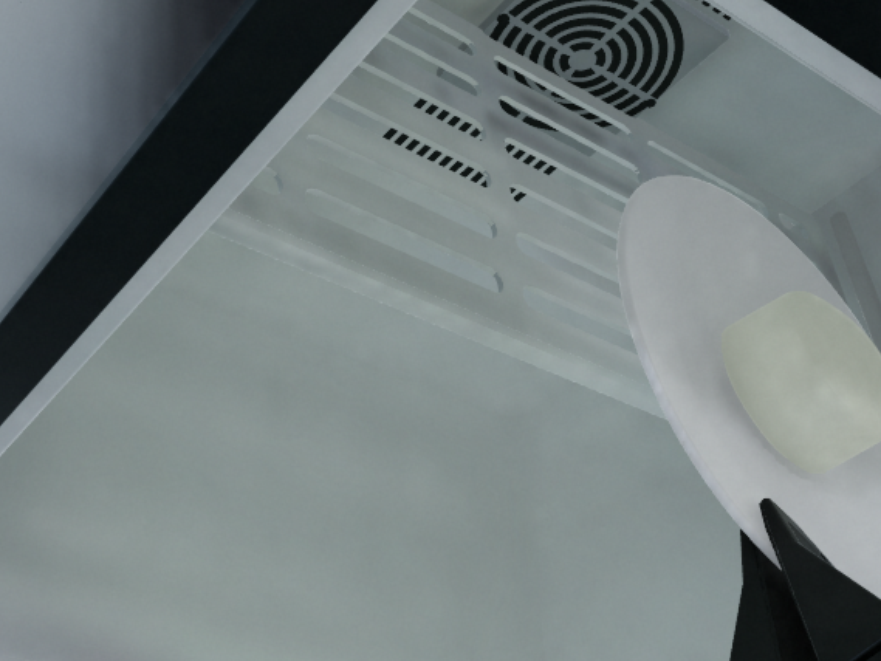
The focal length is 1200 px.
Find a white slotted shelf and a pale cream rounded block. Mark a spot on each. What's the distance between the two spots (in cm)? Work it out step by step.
White slotted shelf: at (305, 245), depth ≈ 37.9 cm
Pale cream rounded block: at (796, 380), depth ≈ 36.5 cm
Offset in the image plane ≈ 15.6 cm
Depth offset = 37.9 − 36.5 = 1.4 cm
Total distance = √(offset in the image plane² + depth offset²) = √(15.6² + 1.4²) = 15.7 cm
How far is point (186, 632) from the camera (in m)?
0.56
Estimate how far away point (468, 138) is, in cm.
47.4
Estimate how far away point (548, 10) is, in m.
0.52
